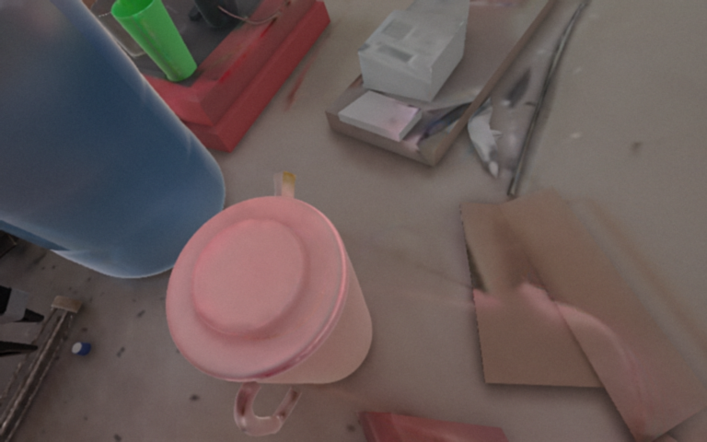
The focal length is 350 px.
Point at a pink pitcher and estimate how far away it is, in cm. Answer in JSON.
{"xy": [315, 369], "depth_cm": 29.5}
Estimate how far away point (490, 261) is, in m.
0.471
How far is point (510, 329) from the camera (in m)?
0.436
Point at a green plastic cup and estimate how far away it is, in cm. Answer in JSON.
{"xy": [136, 16], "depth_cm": 52.8}
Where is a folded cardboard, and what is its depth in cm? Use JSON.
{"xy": [554, 273], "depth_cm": 44.9}
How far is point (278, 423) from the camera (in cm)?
29.9
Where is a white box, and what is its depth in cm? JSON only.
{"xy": [410, 52], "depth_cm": 55.7}
